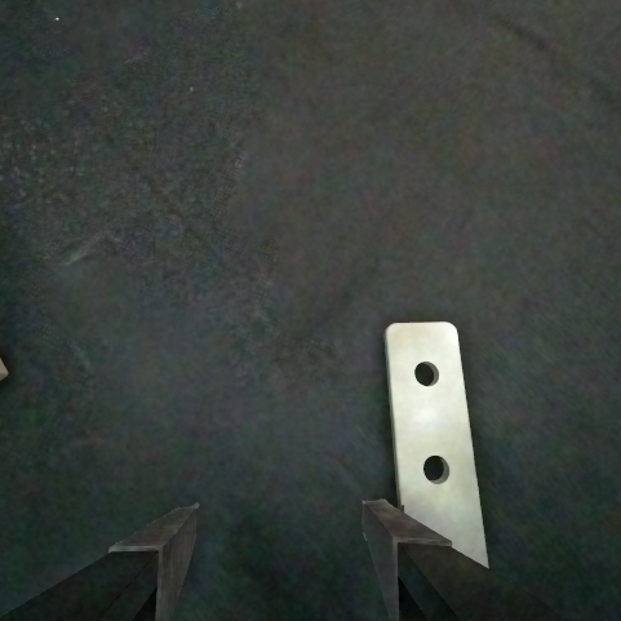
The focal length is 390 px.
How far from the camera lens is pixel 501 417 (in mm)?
170

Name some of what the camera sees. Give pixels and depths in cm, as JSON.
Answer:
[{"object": "whitish strip", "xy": [439, 430], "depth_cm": 16.1}]

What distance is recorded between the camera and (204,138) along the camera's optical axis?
0.635 feet

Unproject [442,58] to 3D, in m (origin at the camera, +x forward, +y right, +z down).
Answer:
(0.209, 0.074, -0.142)

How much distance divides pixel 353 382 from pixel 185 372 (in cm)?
7.2

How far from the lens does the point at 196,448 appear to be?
16.3 centimetres

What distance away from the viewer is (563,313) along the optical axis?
0.592ft

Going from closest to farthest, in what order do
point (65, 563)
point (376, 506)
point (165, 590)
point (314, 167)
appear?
point (165, 590)
point (376, 506)
point (65, 563)
point (314, 167)

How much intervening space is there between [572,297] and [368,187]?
0.106 metres

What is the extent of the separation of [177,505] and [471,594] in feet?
0.372

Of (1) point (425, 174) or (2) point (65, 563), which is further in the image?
(1) point (425, 174)

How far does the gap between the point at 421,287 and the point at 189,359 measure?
0.358ft

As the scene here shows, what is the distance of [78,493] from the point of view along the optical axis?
0.519 feet

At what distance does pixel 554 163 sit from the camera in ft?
0.646

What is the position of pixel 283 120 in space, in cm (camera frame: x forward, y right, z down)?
(19.7, -1.5, -10.1)

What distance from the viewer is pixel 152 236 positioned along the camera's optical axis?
181mm

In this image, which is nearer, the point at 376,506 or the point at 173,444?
the point at 376,506

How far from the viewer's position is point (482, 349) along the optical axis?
0.176 meters
